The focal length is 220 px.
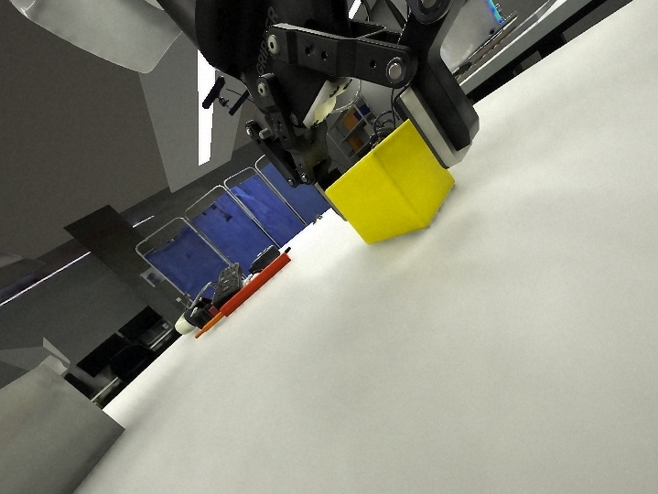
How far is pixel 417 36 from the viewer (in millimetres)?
76

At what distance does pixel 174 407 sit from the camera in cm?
16.9

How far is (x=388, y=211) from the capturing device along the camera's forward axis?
126 mm

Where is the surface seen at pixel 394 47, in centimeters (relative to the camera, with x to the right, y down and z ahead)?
(2.3, -7.0, 7.7)

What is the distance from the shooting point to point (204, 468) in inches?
3.37

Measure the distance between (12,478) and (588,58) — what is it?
0.506 metres

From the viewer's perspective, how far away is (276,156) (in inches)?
6.45

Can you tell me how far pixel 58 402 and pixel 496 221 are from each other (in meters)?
0.354

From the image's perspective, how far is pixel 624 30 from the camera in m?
0.153

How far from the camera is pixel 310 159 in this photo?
0.149 metres

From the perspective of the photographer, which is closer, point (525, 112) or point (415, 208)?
point (415, 208)

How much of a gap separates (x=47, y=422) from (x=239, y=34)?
0.327 m

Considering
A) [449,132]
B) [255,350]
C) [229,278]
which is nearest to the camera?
[449,132]

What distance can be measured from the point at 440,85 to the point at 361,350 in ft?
0.330

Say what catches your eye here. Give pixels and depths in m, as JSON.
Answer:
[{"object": "yellow block", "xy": [384, 199], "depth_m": 0.122}]

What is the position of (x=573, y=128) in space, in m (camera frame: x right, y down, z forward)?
(0.107, -0.052, 0.100)

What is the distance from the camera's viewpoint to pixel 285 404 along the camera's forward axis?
83 mm

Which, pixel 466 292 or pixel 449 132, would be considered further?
pixel 449 132
